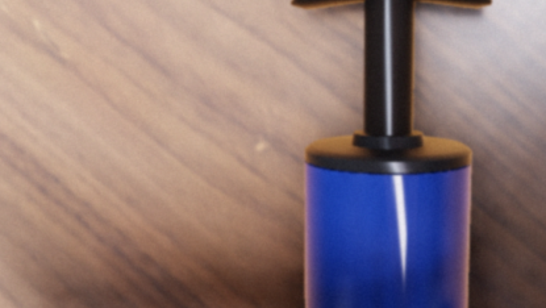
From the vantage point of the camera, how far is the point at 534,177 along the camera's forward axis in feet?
0.51

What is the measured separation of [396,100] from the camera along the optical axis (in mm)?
139

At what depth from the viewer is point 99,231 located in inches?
7.66

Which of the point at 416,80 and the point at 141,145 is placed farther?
the point at 141,145

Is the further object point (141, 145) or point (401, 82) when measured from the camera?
point (141, 145)

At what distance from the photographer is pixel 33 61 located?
0.635 feet

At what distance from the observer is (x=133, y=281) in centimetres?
19.3

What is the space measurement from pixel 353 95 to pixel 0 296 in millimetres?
119

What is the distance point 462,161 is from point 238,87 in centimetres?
6.5

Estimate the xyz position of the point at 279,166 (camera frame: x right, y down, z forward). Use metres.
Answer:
(0.002, 0.003, 0.175)

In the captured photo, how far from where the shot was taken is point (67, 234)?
0.20m

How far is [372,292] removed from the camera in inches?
5.25

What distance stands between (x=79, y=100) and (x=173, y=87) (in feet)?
0.09

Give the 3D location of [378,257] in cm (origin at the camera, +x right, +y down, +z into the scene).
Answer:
(2.1, 2.0, 13.2)

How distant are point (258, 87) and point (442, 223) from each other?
6.3 cm

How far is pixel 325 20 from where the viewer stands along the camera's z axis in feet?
0.54

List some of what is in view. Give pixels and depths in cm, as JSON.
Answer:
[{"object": "blue air pump", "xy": [417, 303], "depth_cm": 13.3}]
